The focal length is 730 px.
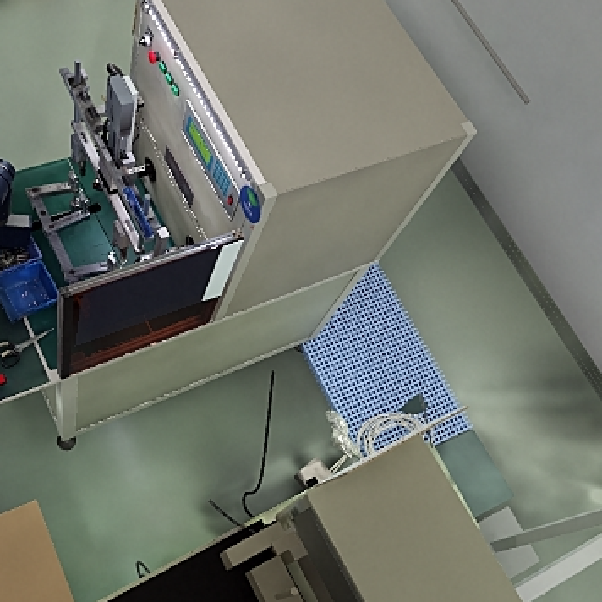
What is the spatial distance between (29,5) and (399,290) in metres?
2.08

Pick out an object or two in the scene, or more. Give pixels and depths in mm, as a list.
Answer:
- dark reddish-brown panel [139, 333]: 1791 mm
- blue bin [32, 273]: 1869 mm

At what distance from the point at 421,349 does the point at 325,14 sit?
1535 millimetres

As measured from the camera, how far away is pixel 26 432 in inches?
94.54

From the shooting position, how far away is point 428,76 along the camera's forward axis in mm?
1773

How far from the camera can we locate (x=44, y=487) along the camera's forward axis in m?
2.34

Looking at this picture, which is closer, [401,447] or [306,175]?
[306,175]

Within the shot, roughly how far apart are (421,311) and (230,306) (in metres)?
1.33

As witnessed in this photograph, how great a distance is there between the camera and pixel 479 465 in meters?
2.82

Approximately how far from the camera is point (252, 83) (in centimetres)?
161.0

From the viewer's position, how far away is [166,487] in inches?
96.67

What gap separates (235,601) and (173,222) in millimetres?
1001

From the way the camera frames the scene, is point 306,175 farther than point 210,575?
No

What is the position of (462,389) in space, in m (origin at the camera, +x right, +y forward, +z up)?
(0.645, 2.972, -0.359)

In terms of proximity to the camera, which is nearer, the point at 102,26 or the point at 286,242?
the point at 286,242

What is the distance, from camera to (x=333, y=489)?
1.58 metres

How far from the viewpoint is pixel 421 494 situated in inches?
64.16

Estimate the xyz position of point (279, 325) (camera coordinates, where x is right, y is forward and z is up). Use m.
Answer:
(-0.071, 2.393, -0.082)
